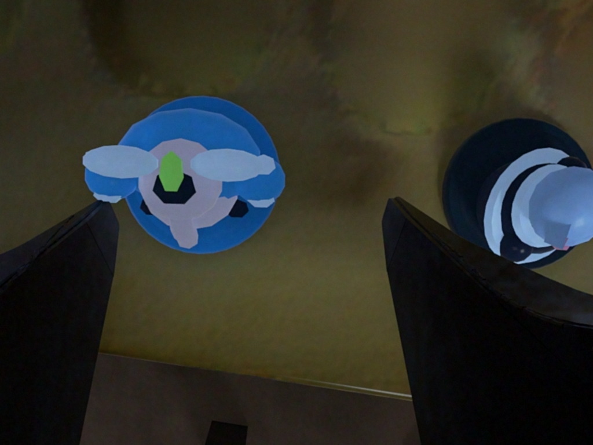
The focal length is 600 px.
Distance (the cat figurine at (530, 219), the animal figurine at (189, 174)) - 8.1 cm
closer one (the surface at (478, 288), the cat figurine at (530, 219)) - the surface at (478, 288)
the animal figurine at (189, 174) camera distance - 13.4 cm
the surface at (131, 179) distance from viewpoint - 14.8 cm
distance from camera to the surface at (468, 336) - 9.6 cm
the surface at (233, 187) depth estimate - 15.1 cm
